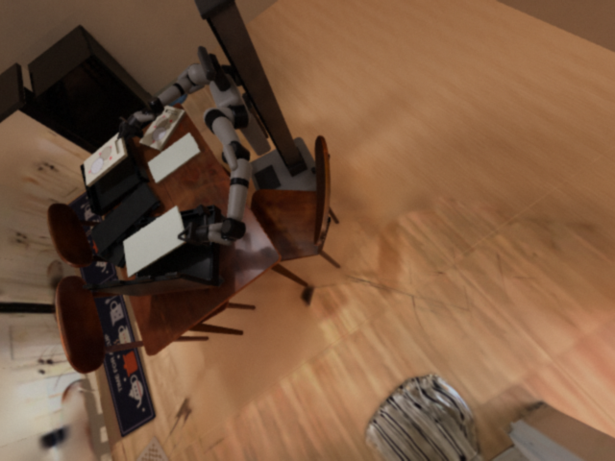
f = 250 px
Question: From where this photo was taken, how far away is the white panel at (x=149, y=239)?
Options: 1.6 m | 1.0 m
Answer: 1.0 m

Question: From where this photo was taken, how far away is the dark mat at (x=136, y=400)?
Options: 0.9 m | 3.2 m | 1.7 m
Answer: 1.7 m

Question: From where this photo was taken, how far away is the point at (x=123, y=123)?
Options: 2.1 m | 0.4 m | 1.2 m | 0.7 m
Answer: 1.2 m

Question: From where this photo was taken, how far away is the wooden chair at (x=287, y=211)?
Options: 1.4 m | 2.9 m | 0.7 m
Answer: 1.4 m

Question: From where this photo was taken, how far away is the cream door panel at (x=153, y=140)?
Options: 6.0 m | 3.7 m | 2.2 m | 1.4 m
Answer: 1.4 m

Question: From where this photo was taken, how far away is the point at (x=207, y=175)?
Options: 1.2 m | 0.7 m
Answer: 1.2 m

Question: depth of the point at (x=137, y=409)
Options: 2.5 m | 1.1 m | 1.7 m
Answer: 1.7 m

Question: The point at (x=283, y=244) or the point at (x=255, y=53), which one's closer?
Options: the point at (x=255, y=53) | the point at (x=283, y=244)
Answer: the point at (x=255, y=53)

